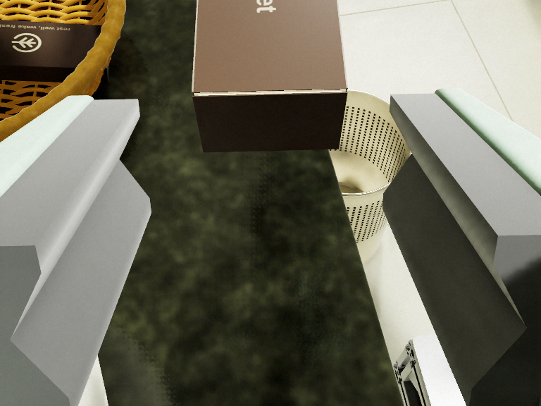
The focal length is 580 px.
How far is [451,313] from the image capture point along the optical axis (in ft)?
0.232

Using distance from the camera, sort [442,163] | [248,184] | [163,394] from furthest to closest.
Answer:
[248,184] > [163,394] > [442,163]

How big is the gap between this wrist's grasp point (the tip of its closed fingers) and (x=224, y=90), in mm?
20

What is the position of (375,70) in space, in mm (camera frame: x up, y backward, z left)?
(314, -1388, -250)

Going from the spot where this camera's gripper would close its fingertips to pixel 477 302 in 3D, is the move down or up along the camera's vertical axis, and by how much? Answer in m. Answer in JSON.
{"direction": "down", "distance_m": 0.020}

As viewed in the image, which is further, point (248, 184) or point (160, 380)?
point (248, 184)

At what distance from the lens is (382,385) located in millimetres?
278

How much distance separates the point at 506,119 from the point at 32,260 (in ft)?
0.209

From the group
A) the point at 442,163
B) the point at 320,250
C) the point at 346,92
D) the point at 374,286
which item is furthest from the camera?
the point at 374,286

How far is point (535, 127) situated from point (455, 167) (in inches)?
53.81

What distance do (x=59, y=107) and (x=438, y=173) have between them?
0.058 m

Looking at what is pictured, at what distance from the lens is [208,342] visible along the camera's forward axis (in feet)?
0.947

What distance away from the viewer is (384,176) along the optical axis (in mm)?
1095

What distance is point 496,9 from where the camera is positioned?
4.880 ft

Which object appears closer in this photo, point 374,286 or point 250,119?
point 250,119

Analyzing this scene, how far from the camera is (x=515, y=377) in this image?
0.199ft

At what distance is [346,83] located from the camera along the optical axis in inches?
4.57

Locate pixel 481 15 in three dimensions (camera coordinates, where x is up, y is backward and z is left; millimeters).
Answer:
(473, -1477, -533)

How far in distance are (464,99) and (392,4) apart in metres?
1.519

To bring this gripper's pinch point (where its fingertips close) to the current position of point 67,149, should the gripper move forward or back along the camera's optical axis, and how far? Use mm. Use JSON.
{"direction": "back", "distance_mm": 27}

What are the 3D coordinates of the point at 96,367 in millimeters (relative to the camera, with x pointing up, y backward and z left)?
(-65, -230, 68)

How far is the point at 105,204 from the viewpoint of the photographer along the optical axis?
0.089 metres

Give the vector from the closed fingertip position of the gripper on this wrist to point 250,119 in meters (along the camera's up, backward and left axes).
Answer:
(0.009, -0.018, 0.003)

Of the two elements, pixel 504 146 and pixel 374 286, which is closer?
pixel 504 146

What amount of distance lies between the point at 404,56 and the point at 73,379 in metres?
1.440

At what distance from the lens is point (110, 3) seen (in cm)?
34.4

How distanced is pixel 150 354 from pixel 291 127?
19.5 cm
